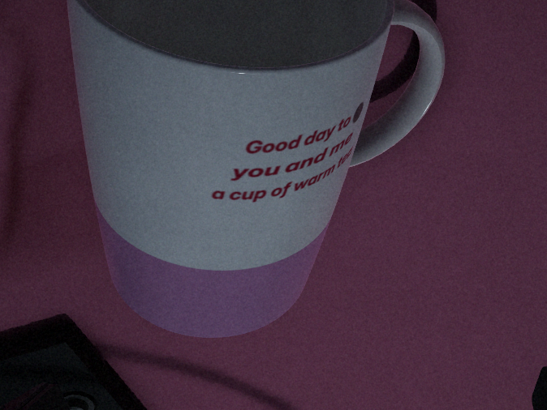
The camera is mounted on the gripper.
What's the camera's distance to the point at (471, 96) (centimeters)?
27.4 centimeters
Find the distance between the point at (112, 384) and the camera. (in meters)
0.366 meters
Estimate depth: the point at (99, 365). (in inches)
14.2 inches
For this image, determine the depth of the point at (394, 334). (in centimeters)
35.3 centimeters
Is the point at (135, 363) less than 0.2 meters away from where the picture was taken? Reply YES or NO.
NO
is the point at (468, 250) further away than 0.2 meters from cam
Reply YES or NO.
YES
